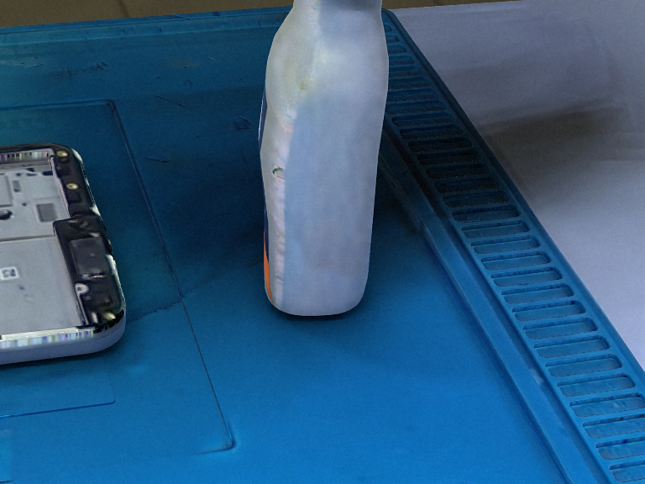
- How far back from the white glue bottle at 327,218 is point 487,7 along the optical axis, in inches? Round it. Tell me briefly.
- I'd say 6 inches.
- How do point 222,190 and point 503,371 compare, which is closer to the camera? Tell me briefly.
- Going with point 503,371.
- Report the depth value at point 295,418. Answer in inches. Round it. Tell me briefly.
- It's roughly 12 inches from the lens.
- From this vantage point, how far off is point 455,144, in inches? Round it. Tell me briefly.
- Around 16 inches.
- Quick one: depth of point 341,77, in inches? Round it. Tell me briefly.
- It's about 12 inches away.
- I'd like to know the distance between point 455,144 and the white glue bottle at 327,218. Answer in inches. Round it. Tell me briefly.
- I get 4 inches.
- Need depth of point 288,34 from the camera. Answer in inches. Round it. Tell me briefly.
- The camera is 12 inches from point 288,34.
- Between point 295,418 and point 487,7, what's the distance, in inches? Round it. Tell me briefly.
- Approximately 8 inches.
